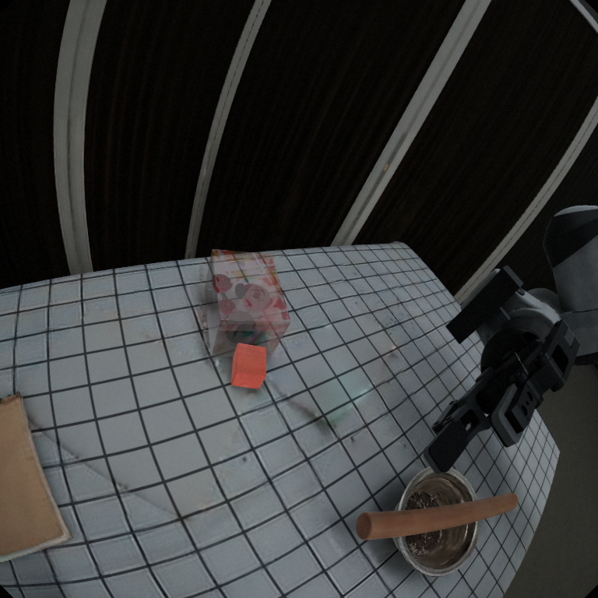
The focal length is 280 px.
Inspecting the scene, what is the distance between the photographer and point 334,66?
55.3 centimetres

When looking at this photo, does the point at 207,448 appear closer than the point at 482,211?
Yes

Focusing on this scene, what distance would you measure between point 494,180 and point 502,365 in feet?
2.399

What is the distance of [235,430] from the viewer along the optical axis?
265mm

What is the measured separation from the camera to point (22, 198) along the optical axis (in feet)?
1.333

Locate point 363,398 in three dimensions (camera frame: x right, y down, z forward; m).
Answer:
(0.084, 0.130, 0.351)

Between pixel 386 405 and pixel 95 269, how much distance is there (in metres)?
0.817

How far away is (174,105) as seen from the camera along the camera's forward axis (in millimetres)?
550

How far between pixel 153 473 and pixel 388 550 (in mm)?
259

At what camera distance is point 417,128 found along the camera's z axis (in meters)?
0.604

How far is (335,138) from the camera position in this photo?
2.246 ft

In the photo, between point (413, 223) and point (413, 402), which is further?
point (413, 223)

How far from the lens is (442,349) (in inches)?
19.16

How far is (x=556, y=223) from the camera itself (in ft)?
0.714

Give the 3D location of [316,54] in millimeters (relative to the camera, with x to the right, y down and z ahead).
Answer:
(45, -624, 540)

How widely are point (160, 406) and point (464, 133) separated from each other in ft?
2.879

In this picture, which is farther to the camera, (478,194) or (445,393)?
(478,194)
